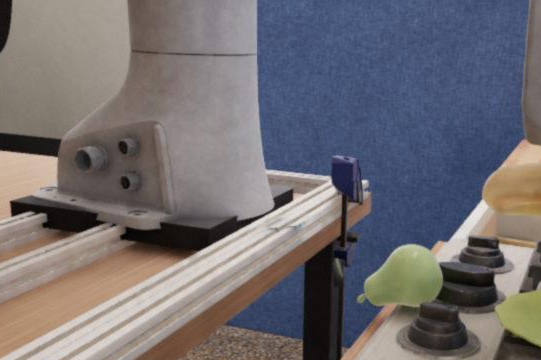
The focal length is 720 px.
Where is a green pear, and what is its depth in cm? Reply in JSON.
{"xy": [411, 262], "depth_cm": 45.3}
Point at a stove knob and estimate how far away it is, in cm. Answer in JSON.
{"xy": [461, 292], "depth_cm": 47.2}
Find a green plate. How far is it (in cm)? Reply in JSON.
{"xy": [537, 323], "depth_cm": 39.5}
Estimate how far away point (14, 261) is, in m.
0.511
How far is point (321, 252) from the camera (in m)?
0.842
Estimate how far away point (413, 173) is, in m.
1.433
